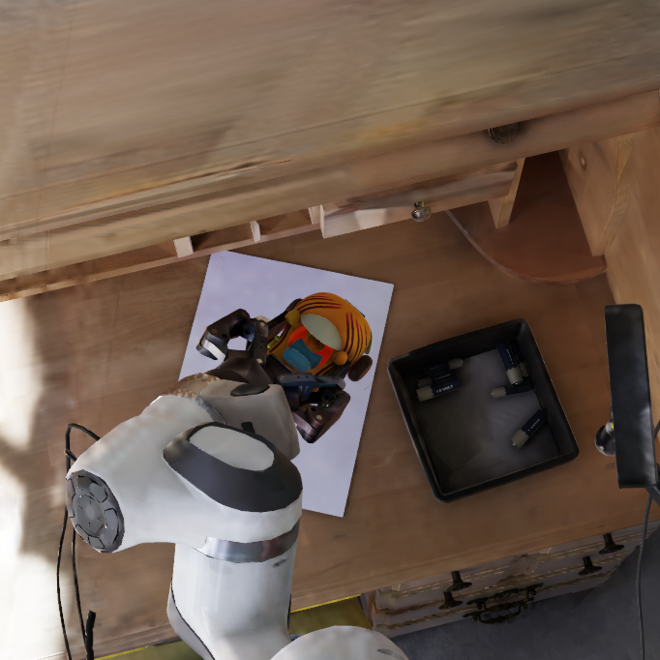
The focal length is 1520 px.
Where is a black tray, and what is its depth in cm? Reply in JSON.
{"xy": [456, 435], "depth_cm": 170.4}
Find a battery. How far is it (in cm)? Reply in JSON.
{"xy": [524, 436], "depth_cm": 168.8}
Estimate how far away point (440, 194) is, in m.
1.573
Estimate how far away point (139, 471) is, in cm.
116.0
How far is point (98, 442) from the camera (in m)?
1.193
